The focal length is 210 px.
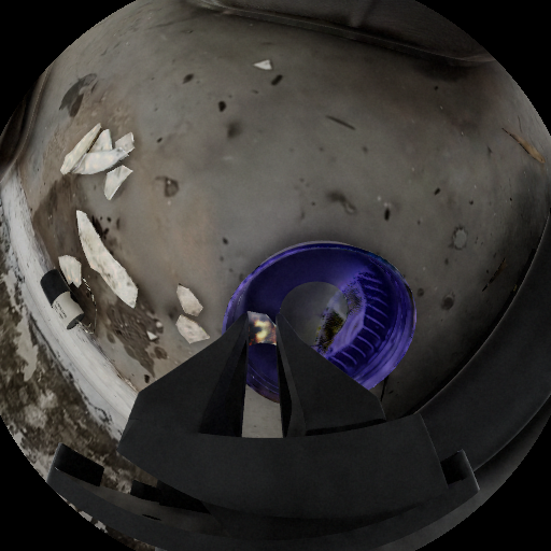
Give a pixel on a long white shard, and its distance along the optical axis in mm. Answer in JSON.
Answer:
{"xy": [103, 258], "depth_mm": 131}

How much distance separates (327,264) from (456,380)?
0.121 metres

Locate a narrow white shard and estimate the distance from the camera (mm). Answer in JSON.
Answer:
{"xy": [94, 165], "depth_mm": 109}

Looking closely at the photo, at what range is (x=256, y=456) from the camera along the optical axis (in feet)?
0.099

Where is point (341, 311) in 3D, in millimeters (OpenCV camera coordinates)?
(43, 23, 132)

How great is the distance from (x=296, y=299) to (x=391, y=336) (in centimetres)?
6.6

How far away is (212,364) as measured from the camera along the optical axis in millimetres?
58

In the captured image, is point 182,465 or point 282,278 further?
point 282,278

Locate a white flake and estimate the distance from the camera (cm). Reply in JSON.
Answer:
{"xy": [188, 329], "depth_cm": 14.3}

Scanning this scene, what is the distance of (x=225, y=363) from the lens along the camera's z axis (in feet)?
0.193

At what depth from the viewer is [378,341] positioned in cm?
13.0

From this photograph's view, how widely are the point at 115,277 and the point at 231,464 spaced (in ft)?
0.526

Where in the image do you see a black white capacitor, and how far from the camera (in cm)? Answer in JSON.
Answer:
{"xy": [65, 311], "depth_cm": 12.9}

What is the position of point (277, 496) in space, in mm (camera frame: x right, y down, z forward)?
(0, 40, 24)

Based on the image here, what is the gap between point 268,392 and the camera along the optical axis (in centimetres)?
12.0

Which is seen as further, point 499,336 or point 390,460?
point 499,336

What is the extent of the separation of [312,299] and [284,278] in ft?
0.074

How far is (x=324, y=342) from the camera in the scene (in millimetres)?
138

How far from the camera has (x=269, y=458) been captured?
30mm

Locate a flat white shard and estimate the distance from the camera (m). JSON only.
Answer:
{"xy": [113, 178], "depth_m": 0.114}

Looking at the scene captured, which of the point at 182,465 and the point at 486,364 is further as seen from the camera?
the point at 486,364

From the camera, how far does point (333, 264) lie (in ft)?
0.401
